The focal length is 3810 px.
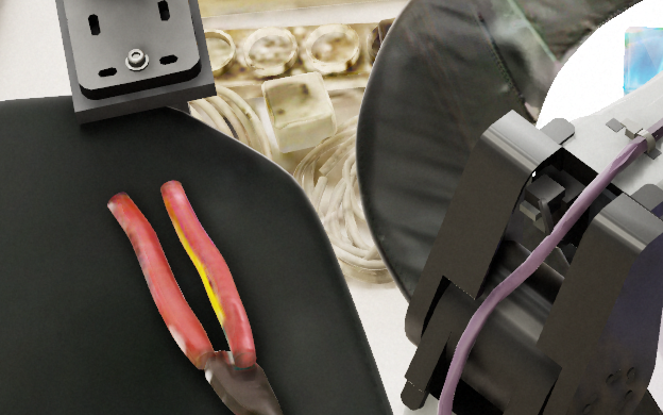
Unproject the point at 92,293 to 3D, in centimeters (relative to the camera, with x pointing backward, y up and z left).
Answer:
(-209.1, -4.7, 13.1)

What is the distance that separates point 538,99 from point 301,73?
550mm

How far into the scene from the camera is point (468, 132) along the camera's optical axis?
81.59 inches

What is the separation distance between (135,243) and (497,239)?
1.720ft

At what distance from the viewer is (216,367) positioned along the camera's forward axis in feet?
6.696

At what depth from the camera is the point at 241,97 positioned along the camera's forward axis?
2624 mm

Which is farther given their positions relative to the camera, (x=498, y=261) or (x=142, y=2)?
(x=142, y=2)

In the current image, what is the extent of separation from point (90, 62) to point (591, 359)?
0.627m

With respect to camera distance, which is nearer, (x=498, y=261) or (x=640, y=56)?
(x=498, y=261)

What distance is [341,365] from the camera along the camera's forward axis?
2.041m

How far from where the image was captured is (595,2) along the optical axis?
83.37 inches

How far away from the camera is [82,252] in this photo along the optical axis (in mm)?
2106

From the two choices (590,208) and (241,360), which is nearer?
(590,208)

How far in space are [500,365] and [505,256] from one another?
0.163ft

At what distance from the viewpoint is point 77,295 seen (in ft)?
6.863

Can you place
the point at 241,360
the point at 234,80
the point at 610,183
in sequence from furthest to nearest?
the point at 234,80 → the point at 241,360 → the point at 610,183

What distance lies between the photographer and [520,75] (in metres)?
2.092

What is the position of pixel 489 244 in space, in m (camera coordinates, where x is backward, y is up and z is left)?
(-1.603, -0.015, -0.066)

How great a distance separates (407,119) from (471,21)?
0.244 ft

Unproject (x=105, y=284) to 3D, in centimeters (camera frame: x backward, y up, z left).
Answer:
(-209.3, -4.2, 12.4)

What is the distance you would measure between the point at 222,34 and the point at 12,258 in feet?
1.812

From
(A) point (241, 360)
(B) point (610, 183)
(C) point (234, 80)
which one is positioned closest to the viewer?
(B) point (610, 183)

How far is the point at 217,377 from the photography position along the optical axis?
6.678 ft
